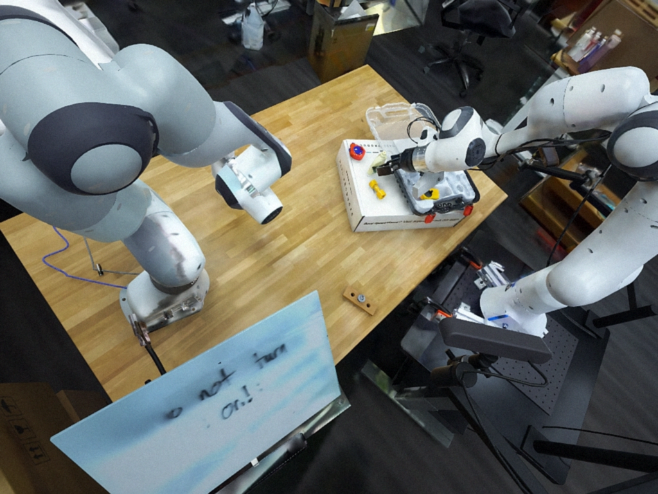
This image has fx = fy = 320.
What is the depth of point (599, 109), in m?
0.612
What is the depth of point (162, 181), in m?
1.065
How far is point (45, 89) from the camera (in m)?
0.295
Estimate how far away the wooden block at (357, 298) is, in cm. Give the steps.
Actual size ~ 11.5 cm
Edge pixels: (345, 290), (375, 311)
Apparent size = sqrt((375 - 345)**2 + (311 - 290)**2) = 37 px
Distance from the camera = focal length * actual size / apparent size = 320 * 11.5 / 37 = 99.5 cm
